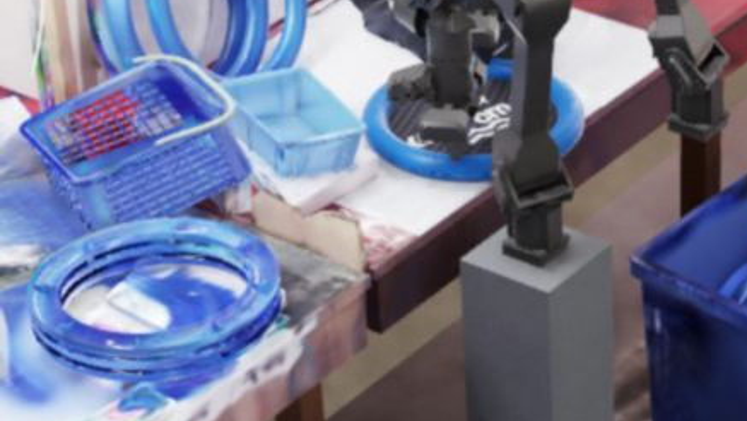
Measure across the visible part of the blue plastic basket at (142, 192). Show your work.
Physical size ≈ 19.2 cm
Opposite edges: (106, 81), (179, 210)
Size in pixels = √((179 − 106)² + (210 − 81)²) = 148 px
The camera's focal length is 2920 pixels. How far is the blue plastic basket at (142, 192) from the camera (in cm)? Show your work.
Depth = focal length × physical size / size in pixels = 2920 × 19.2 / 148 = 378.8 cm
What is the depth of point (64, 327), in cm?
348.2
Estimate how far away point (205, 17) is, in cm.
411.4
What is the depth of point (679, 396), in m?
4.384
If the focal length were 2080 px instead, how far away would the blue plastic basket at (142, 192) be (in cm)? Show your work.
Depth = focal length × physical size / size in pixels = 2080 × 19.2 / 148 = 269.8 cm
